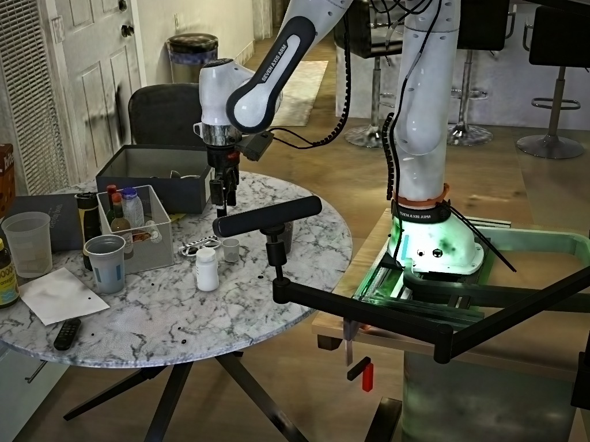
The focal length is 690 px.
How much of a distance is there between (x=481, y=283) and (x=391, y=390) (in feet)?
3.181

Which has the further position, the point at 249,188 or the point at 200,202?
the point at 249,188

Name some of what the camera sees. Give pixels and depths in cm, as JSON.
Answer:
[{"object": "white paper sheet", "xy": [66, 295], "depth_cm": 167.7}, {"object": "translucent plastic cup", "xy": [29, 232], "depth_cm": 168.9}]

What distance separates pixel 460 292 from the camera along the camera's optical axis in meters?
1.478

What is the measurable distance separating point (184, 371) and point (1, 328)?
624 millimetres

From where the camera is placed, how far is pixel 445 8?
134.2 centimetres

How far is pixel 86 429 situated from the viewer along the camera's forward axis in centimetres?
229.0

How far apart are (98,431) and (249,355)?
0.609 metres

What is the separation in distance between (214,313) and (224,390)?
0.922 metres

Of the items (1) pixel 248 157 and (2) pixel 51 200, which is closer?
(1) pixel 248 157

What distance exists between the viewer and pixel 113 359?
4.795 ft

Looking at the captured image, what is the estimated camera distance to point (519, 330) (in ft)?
4.632

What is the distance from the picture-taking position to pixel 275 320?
62.26 inches

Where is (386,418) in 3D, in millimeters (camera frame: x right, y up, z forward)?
(289, -627, 2194)

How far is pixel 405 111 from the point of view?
1398mm

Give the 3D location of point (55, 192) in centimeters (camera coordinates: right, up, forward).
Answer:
(-76.6, 9.1, 221.7)

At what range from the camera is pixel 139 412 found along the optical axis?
235.5cm

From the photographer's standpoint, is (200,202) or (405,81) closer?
(405,81)
